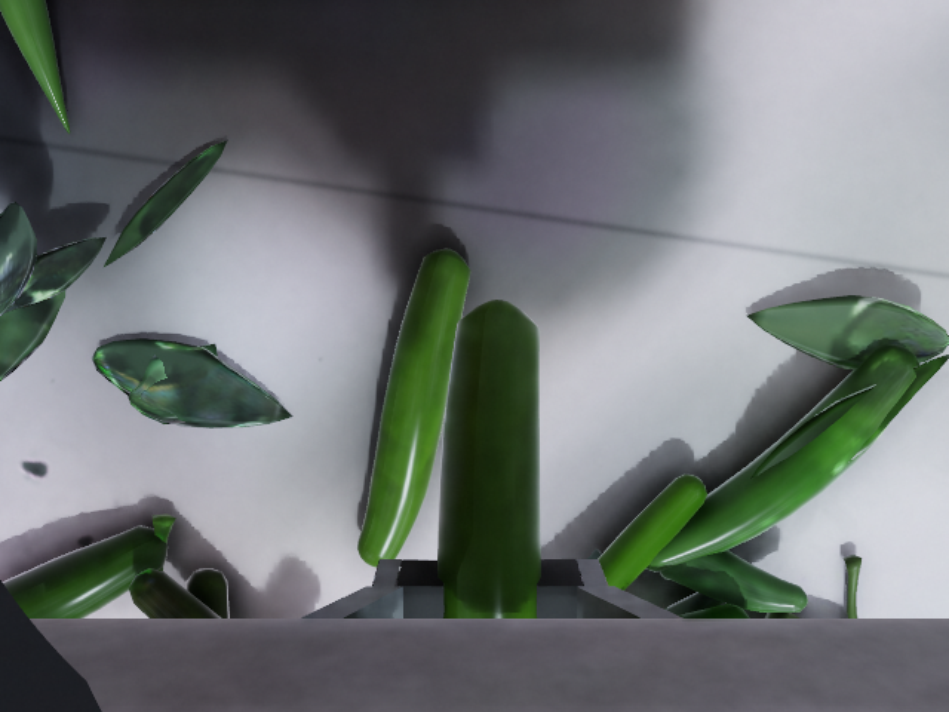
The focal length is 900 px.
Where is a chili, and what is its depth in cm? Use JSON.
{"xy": [765, 502], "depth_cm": 30.3}
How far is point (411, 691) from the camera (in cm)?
12.4
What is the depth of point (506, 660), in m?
0.132
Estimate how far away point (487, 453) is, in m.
0.173
